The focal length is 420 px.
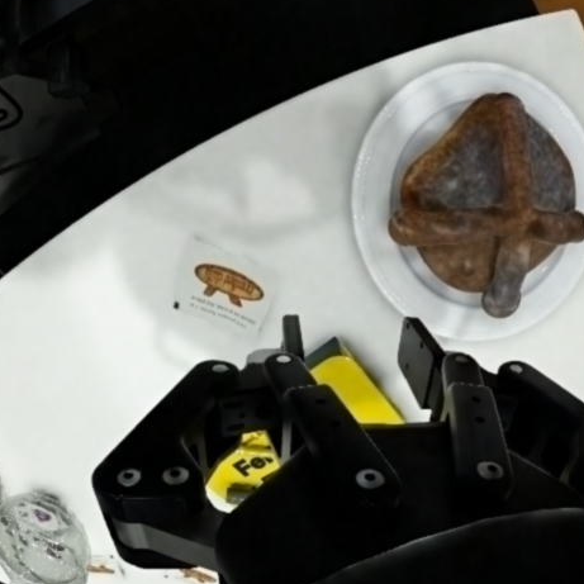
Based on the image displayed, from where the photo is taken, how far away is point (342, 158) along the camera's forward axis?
0.25 meters

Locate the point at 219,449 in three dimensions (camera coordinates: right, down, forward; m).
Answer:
(-0.021, 0.046, 0.117)

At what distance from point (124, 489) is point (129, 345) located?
23.4cm

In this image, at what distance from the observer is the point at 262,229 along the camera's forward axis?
26.4cm

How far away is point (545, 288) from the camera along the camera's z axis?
0.879 feet

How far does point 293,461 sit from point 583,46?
33.2 centimetres

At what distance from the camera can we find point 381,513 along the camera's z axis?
0.07 meters

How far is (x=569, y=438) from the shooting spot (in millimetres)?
95

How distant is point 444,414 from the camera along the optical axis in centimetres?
10.9

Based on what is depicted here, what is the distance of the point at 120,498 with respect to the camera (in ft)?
0.23

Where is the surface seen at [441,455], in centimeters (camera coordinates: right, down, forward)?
(3.5, 3.7, 8.7)

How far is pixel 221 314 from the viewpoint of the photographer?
0.917 ft

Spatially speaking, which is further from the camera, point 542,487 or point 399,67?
point 399,67

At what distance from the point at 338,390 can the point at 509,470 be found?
0.693 ft

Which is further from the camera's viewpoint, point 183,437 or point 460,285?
point 460,285

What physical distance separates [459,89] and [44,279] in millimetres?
307
